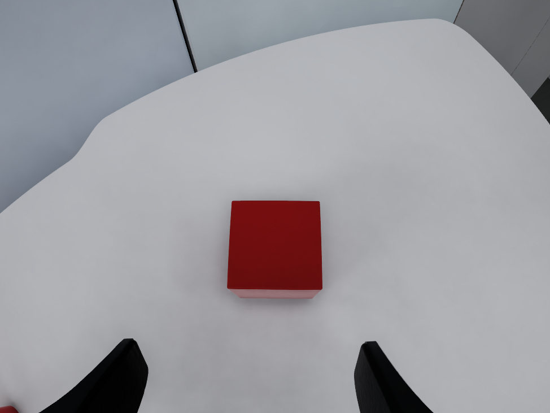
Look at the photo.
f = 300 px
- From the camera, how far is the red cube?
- about 151 millimetres
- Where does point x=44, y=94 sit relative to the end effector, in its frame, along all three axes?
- left 187 millimetres, up 123 millimetres, forward 139 millimetres
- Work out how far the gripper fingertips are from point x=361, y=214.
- about 135 millimetres
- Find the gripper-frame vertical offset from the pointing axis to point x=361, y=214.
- up 15 millimetres
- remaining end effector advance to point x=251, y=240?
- about 57 millimetres
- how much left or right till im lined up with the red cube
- right 17 millimetres
